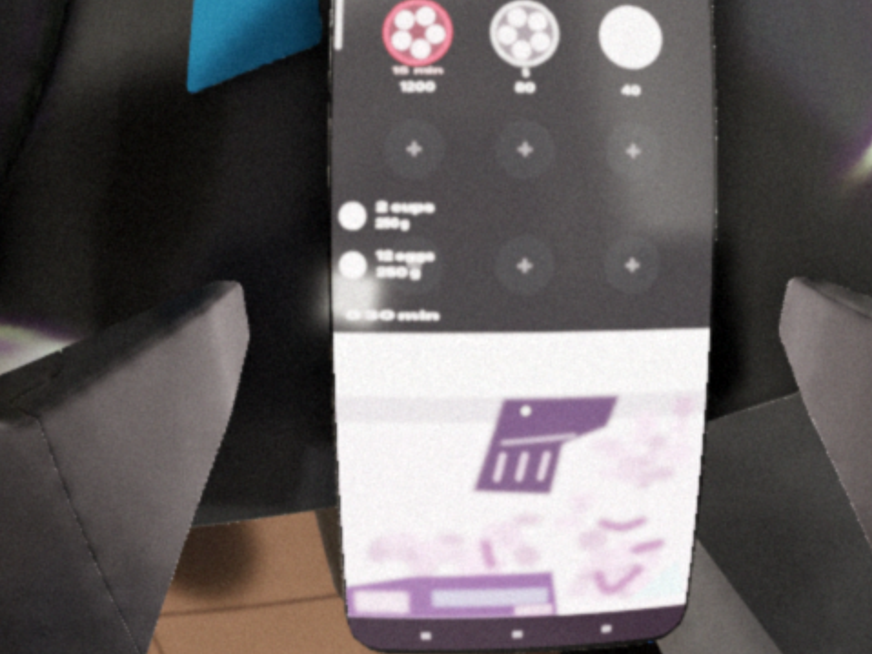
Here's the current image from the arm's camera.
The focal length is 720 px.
The black smartphone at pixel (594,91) is positioned to the gripper's right.
The planar move that aligns the end effector with the spot at pixel (541,95) is 1 cm right and 3 cm up.
The displacement from the fingertips to the spot at pixel (528,235) in the end-effector frame is 0 cm right, 0 cm up and 2 cm forward.
The separation between the fingertips and the spot at pixel (31,283) measures 11 cm.
The approach-axis offset between the TCP and the black smartphone is 3 cm.
Counting only the direction the gripper points, the spot at pixel (541,95) is ahead of the jaw tips by 3 cm.
